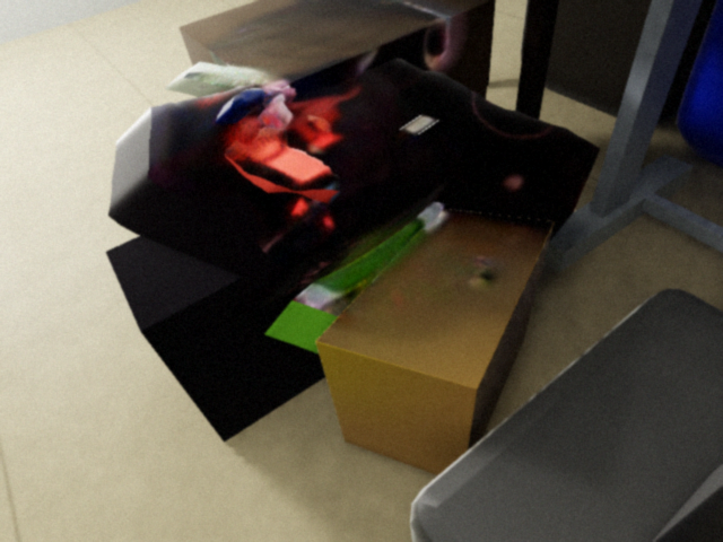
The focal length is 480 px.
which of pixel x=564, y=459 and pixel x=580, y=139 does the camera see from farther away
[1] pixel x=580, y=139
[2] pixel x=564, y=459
1
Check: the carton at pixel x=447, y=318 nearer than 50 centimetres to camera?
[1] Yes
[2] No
2
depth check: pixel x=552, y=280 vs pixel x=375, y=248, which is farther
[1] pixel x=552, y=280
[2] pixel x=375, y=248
1
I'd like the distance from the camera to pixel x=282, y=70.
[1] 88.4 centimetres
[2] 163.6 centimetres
1
